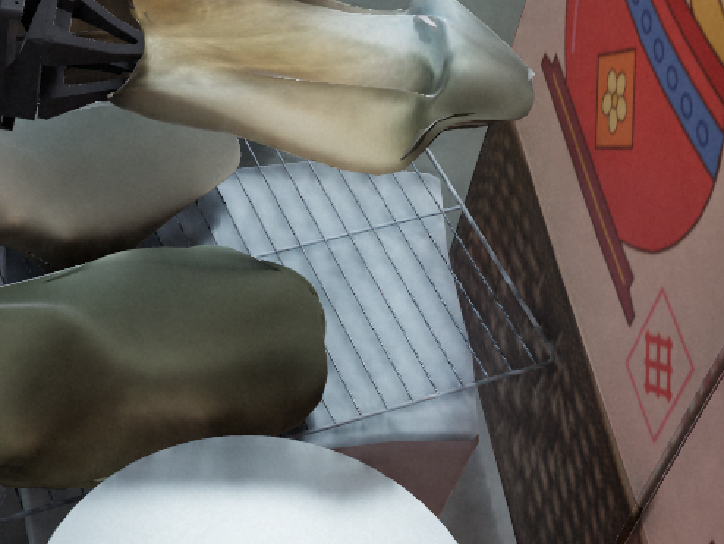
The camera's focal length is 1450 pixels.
what is distance of the oven mitt at column 409, row 71 to the camera
Round it.
Somewhere near 1.0 m.
In three-dimensional space, how far apart are point column 46, row 132 and the oven mitt at column 409, row 71? Round it.
Roughly 0.4 m in a straight line.
From the camera's point of view, is point column 46, row 132 more than 0.99 m away?
yes
From this vantage point, how far off is point column 188, row 192? Round it.
I'd say 1.3 m.
How far into the scene is point column 88, row 210, counting from the camera? Round it.
Roughly 1.2 m from the viewpoint.
Could you estimate how far point column 144, row 241 is from the camera? Round it.
I'd estimate 1.3 m.
